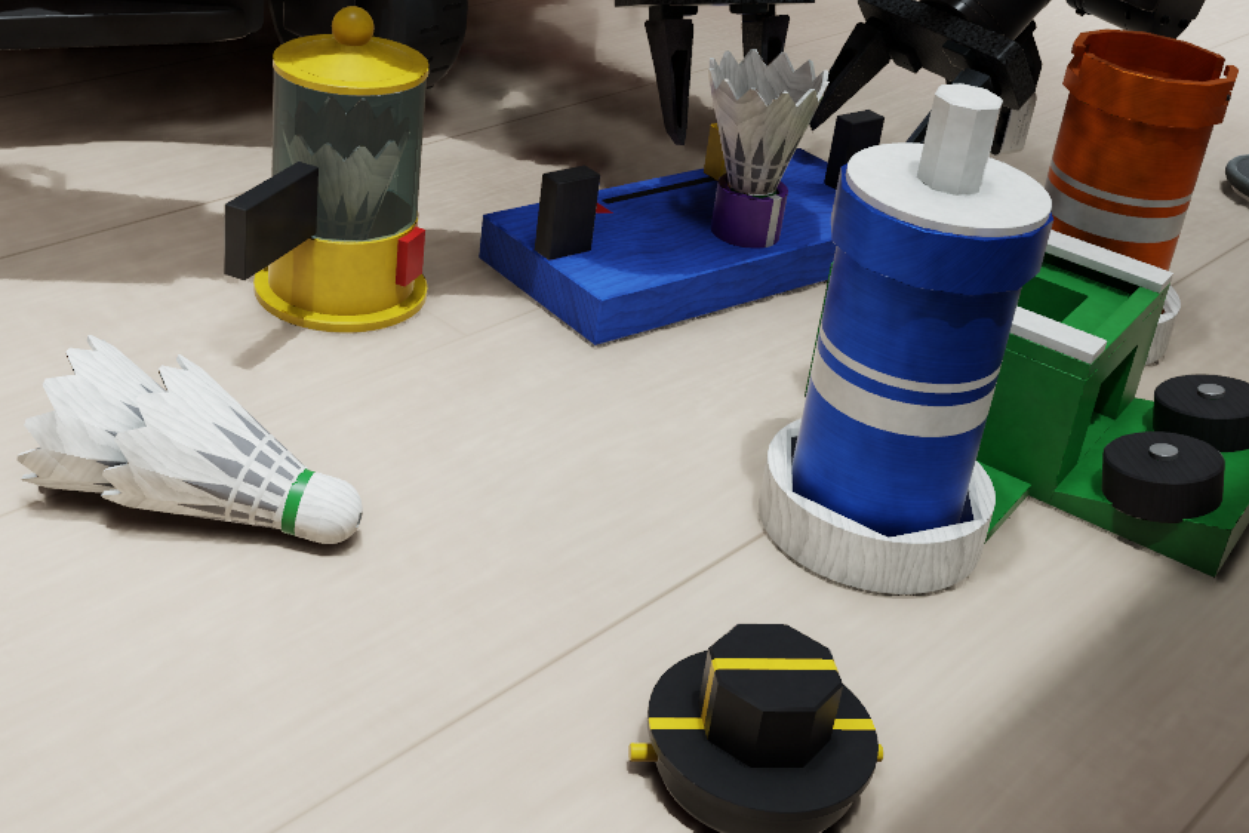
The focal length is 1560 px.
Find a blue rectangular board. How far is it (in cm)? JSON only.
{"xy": [685, 267], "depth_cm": 81.0}
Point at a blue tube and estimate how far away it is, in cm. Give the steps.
Location: (886, 397)
Endpoints: (818, 339), (997, 381)
Size in the image = √((997 - 818)² + (381 - 339)²) = 184 px
True size ≈ 7.1 cm
Distance from the camera = focal length × true size / size in the image = 1560 × 7.1 / 184 = 60.2 cm
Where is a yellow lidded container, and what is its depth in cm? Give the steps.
Location: (331, 234)
Endpoints: (324, 331), (326, 34)
Size in the image = √((326 - 324)² + (331 - 34)²) = 297 px
True size ≈ 14.4 cm
Distance from the camera = focal length × true size / size in the image = 1560 × 14.4 / 297 = 75.6 cm
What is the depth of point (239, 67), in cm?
107.4
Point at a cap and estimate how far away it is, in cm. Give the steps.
Location: (748, 737)
Endpoints: (680, 660), (847, 809)
Size in the image = √((847 - 680)² + (809 - 660)²) = 224 px
True size ≈ 7.8 cm
Distance from the camera = focal length × true size / size in the image = 1560 × 7.8 / 224 = 54.3 cm
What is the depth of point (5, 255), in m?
0.800
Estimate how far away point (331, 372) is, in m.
0.734
